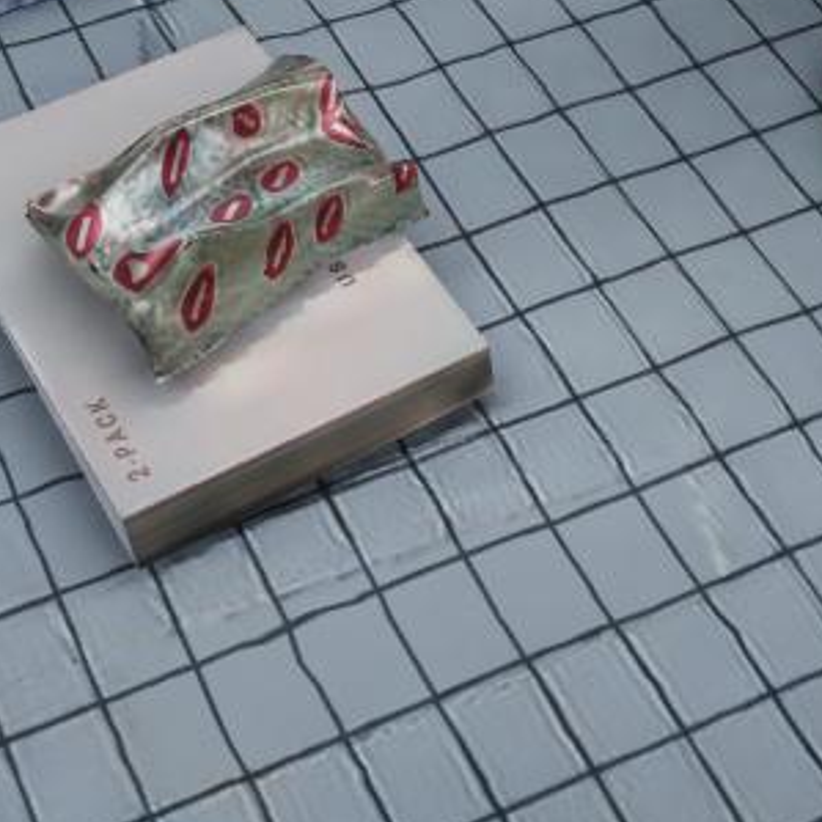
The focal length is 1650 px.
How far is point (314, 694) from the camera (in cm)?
61.9
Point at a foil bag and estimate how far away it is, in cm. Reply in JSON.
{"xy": [193, 210], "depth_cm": 65.9}
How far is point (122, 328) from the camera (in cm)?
66.0
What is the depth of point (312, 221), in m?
0.651
